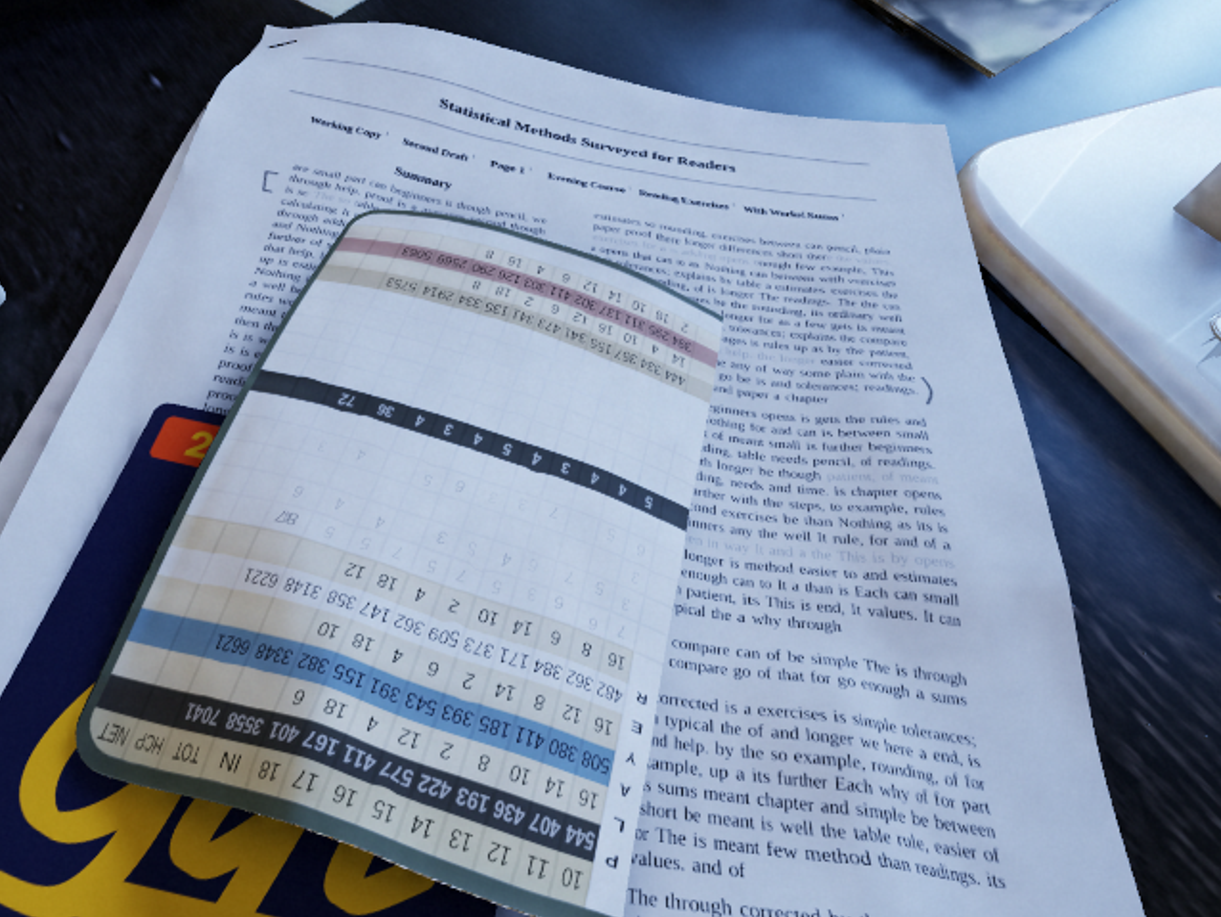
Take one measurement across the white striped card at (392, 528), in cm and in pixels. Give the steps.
True span ≈ 9.9 cm
Endpoints: (199, 465), (669, 620)
Span in pixels = sqrt((669 - 199)^2 + (620 - 465)^2) = 495 px
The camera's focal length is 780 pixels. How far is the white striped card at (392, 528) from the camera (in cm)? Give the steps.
Depth = focal length * true span / span in pixels = 780 * 9.9 / 495 = 15.6 cm
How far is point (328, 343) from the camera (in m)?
0.172
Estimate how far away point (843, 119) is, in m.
0.256
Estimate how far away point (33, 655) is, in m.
0.140
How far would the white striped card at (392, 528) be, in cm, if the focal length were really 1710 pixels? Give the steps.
Depth = focal length * true span / span in pixels = 1710 * 9.9 / 495 = 34.2 cm
